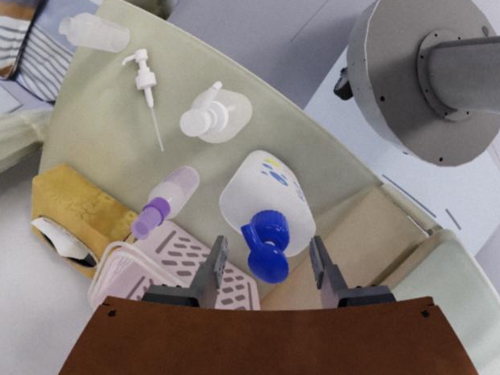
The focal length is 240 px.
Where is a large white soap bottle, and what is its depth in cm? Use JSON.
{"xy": [270, 180], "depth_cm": 19.6}
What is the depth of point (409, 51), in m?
0.429
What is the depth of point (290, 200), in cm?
19.5
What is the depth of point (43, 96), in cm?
34.0
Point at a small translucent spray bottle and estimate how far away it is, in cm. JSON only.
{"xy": [171, 187], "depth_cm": 23.8}
